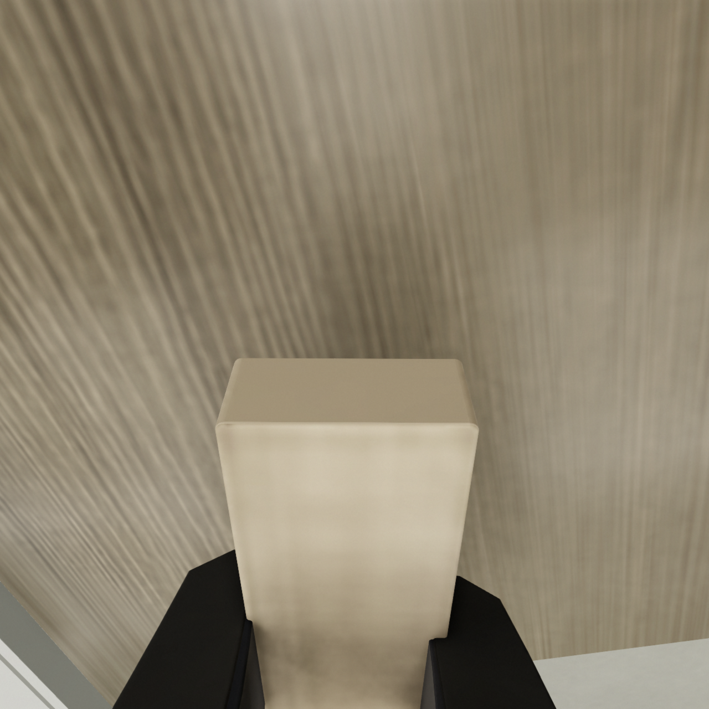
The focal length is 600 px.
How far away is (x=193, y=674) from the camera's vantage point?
78mm

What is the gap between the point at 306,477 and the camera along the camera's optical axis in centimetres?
7.1

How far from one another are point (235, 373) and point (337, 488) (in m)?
0.019

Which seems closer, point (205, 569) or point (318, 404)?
point (318, 404)

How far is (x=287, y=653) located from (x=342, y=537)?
0.028 metres

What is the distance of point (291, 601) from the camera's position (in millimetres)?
84

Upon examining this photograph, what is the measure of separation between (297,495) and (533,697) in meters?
0.043

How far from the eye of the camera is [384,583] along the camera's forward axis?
3.22 inches

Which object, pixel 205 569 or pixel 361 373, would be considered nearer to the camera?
pixel 361 373

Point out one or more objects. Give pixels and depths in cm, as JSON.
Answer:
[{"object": "light wooden block", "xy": [381, 513], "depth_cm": 7.4}]

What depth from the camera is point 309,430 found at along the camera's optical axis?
2.62 inches

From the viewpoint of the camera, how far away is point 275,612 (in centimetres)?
8.6

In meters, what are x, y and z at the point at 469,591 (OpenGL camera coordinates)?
(0.019, -0.039, -0.097)

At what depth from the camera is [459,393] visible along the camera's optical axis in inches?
2.79

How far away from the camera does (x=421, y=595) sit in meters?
0.083

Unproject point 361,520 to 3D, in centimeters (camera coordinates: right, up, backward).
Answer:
(0.1, -2.1, -7.5)

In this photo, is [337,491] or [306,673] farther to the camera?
[306,673]

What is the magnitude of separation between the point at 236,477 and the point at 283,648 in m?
0.036
